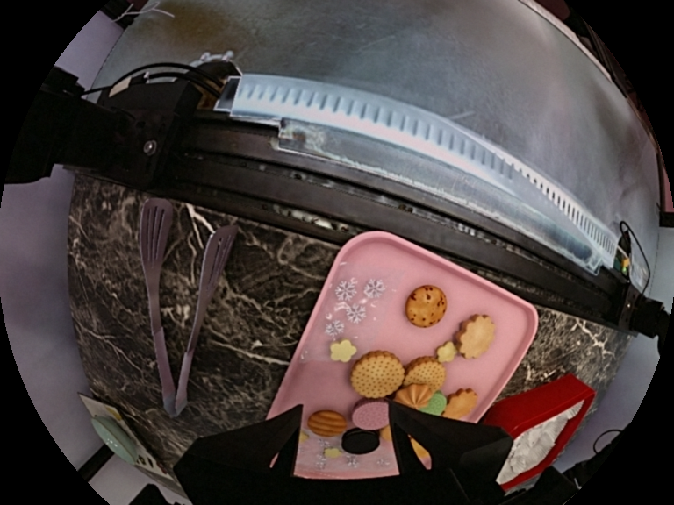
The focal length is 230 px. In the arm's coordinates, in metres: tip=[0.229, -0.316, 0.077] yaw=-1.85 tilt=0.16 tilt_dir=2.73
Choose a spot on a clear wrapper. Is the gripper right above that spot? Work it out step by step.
Clear wrapper: pixel (347, 337)
Going straight down, the gripper lands at: (345, 356)
Error right in the image ~ 0.001 m
Error up in the image ~ 0.016 m
Image right, in the arm's axes = (cos(yaw), sin(yaw)) = (cos(-1.85), sin(-1.85)) = (-0.276, -0.961)
Image up, in the arm's axes = (-sin(yaw), cos(yaw)) = (0.961, -0.276)
Move = error right * image right + error up * image up = 0.001 * (-0.276, -0.961) + 0.016 * (0.961, -0.276) = (0.015, -0.005) m
New position = tip + move = (0.229, -0.316) + (0.015, -0.005) = (0.244, -0.321) m
Distance to move = sqrt(0.015**2 + (-0.005)**2) = 0.016 m
Lined up (within 0.02 m)? 0.016 < 0.02, so yes
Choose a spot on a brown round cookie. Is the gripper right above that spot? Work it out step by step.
Brown round cookie: pixel (423, 307)
Going straight down, the gripper lands at: (345, 356)
Error right in the image ~ 0.059 m
Error up in the image ~ 0.041 m
Image right, in the arm's axes = (cos(yaw), sin(yaw)) = (cos(-1.85), sin(-1.85)) = (-0.276, -0.961)
Image up, in the arm's axes = (-sin(yaw), cos(yaw)) = (0.961, -0.276)
Move = error right * image right + error up * image up = 0.059 * (-0.276, -0.961) + 0.041 * (0.961, -0.276) = (0.023, -0.068) m
New position = tip + move = (0.229, -0.316) + (0.023, -0.068) = (0.252, -0.384) m
Distance to move = sqrt(0.023**2 + (-0.068)**2) = 0.072 m
Lined up (within 0.02 m)? 0.072 >= 0.02, so no
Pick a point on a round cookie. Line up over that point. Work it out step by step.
Round cookie: pixel (376, 373)
Going straight down, the gripper lands at: (345, 356)
Error right in the image ~ 0.024 m
Error up in the image ~ -0.016 m
Image right, in the arm's axes = (cos(yaw), sin(yaw)) = (cos(-1.85), sin(-1.85)) = (-0.276, -0.961)
Image up, in the arm's axes = (-sin(yaw), cos(yaw)) = (0.961, -0.276)
Move = error right * image right + error up * image up = 0.024 * (-0.276, -0.961) + (-0.016) * (0.961, -0.276) = (-0.022, -0.019) m
New position = tip + move = (0.229, -0.316) + (-0.022, -0.019) = (0.207, -0.335) m
Distance to move = sqrt((-0.022)**2 + (-0.019)**2) = 0.029 m
Lined up already (within 0.02 m)? 0.029 >= 0.02, so no
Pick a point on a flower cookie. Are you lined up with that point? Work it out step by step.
Flower cookie: pixel (469, 335)
Going straight down, the gripper lands at: (345, 356)
Error right in the image ~ 0.105 m
Error up in the image ~ 0.014 m
Image right, in the arm's axes = (cos(yaw), sin(yaw)) = (cos(-1.85), sin(-1.85)) = (-0.276, -0.961)
Image up, in the arm's axes = (-sin(yaw), cos(yaw)) = (0.961, -0.276)
Move = error right * image right + error up * image up = 0.105 * (-0.276, -0.961) + 0.014 * (0.961, -0.276) = (-0.016, -0.105) m
New position = tip + move = (0.229, -0.316) + (-0.016, -0.105) = (0.213, -0.421) m
Distance to move = sqrt((-0.016)**2 + (-0.105)**2) = 0.106 m
Lined up (within 0.02 m)? 0.106 >= 0.02, so no
